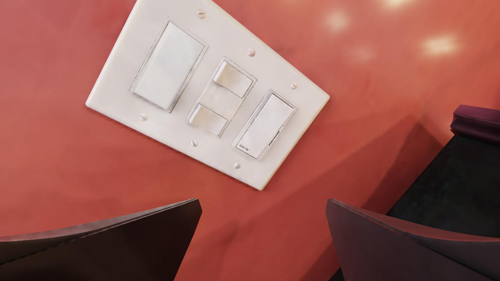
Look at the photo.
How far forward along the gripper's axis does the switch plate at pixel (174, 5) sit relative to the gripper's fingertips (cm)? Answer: 9.8
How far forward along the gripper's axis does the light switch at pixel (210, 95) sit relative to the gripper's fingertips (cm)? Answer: 8.6
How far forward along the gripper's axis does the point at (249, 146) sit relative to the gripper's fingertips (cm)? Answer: 8.0
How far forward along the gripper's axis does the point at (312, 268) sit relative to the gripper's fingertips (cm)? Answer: 5.8
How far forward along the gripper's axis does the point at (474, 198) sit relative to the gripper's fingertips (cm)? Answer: 3.5
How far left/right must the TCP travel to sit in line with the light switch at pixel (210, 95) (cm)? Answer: 4.9 left
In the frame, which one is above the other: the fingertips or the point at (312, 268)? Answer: the fingertips
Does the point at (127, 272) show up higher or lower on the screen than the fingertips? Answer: lower
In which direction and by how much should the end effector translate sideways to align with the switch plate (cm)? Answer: 6.7 left
